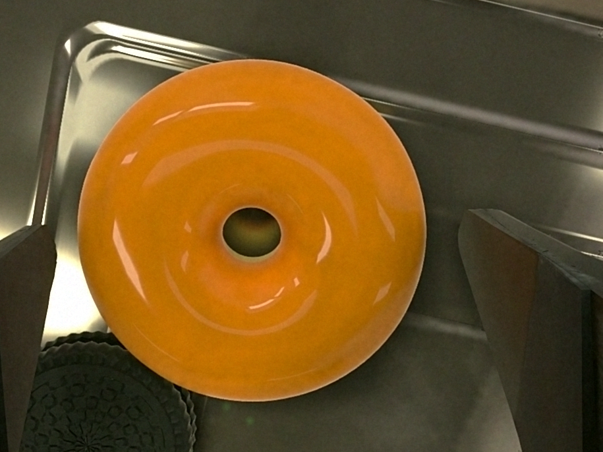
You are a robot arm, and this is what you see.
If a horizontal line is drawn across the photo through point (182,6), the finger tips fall below it.
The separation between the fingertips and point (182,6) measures 5 centimetres.
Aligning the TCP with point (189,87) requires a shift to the left.
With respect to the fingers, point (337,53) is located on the right.
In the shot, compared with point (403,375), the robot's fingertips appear higher.
